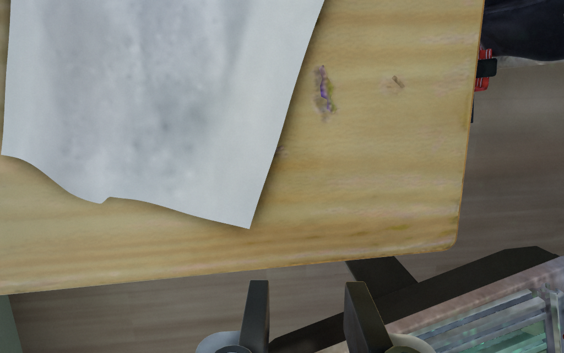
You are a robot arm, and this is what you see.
(1) Can you tell how far the spot at <142, 218> is from the camera?
a. 0.178 m b. 0.088 m c. 0.358 m d. 0.044 m
Solution: a
(2) Need the camera-distance difference: the spot at <242, 310> minus the spot at <362, 110>.
a. 2.299 m b. 1.116 m
Solution: b
(3) Determine whether the spot at <25, 333> is positioned at a distance of less than 3 m from the camera.
a. No b. Yes
Solution: b
(4) Depth to the spot at <100, 161>, please.
a. 0.165 m b. 0.116 m
Solution: a
(5) Tell me the distance from the viewpoint to the spot at <49, 251>.
a. 0.362 m b. 0.177 m
Solution: b
